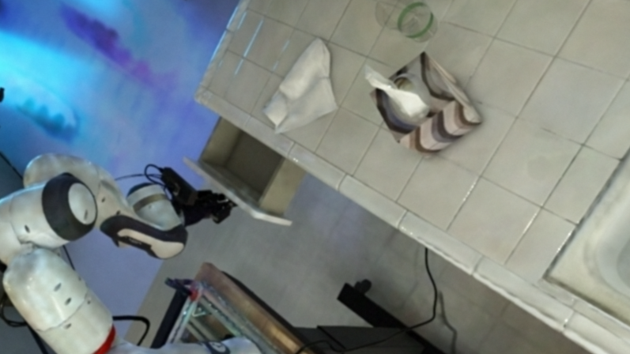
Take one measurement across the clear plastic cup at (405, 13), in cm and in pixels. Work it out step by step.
Physical span ≈ 8.8 cm
Endpoints: (380, 25), (427, 3)
Apparent span = √((427 - 380)² + (25 - 3)²) = 52 px
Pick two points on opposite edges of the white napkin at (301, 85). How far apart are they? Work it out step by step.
Physical span ≈ 17.0 cm
Endpoints: (265, 104), (329, 71)
Apparent span = √((329 - 265)² + (104 - 71)²) = 72 px
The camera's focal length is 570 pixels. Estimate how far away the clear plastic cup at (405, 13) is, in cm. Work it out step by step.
Distance = focal length × physical span / apparent span = 570 × 8.8 / 52 = 96.5 cm
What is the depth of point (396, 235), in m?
2.037
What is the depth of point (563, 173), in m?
0.885
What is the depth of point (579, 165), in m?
0.872
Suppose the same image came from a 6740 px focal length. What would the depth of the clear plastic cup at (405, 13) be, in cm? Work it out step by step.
Distance = focal length × physical span / apparent span = 6740 × 8.8 / 52 = 1140.6 cm
